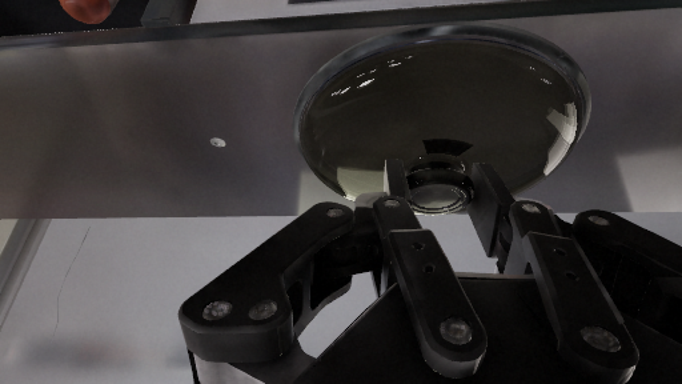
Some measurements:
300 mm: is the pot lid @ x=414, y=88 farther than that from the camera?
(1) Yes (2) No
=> (2) No
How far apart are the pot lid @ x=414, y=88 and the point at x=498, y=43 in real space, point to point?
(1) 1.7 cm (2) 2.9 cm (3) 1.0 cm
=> (2) 2.9 cm
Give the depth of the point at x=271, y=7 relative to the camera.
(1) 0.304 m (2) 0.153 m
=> (2) 0.153 m
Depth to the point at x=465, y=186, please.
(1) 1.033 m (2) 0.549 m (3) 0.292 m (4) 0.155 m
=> (4) 0.155 m
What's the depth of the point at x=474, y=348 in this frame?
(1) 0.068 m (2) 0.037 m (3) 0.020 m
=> (1) 0.068 m
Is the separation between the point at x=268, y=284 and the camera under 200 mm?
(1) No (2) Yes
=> (2) Yes
